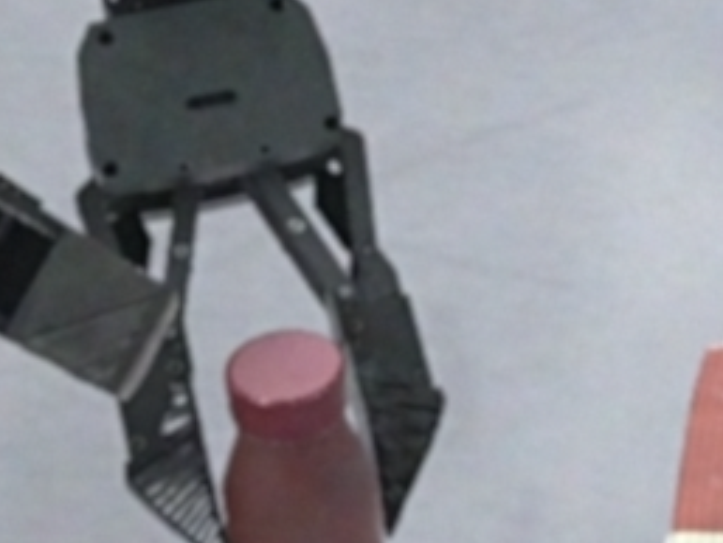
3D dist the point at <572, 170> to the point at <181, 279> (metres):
1.58
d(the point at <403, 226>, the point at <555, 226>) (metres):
0.16
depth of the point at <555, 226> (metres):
2.07
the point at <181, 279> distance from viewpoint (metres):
0.60
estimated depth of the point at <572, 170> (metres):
2.16
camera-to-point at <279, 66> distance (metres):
0.61
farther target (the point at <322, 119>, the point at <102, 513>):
point at <102, 513>
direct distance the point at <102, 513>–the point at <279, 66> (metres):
1.21
